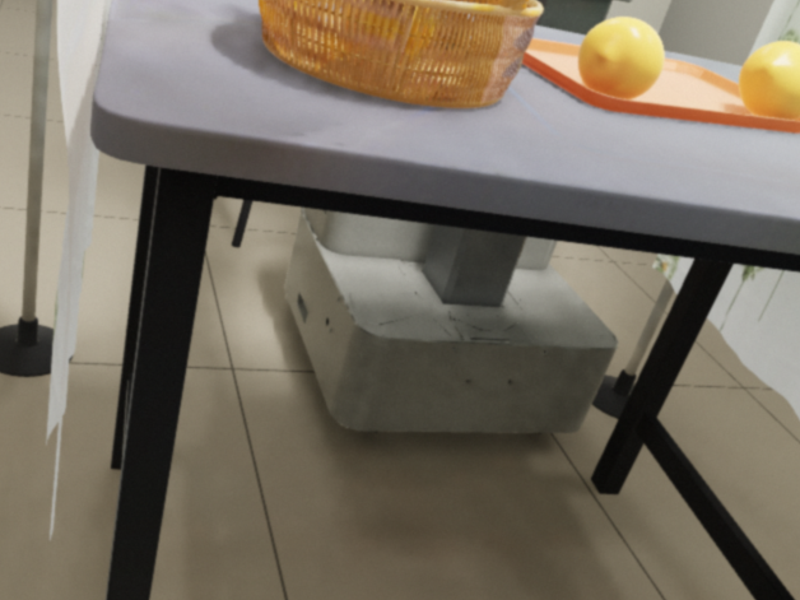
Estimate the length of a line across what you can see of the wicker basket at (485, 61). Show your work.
Actual span ≈ 22.5 cm
Edges: (262, 19), (537, 19)
Span in the image = 537 - 262 = 275 px
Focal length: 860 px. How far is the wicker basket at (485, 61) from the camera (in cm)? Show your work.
Distance from the camera = focal length * actual span / span in the image = 860 * 22.5 / 275 = 70.4 cm
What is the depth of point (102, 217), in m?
2.035
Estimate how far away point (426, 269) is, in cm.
158.6
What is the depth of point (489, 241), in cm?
146.3
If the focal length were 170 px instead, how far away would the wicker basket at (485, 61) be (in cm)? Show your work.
Distance from the camera = focal length * actual span / span in the image = 170 * 22.5 / 275 = 13.9 cm
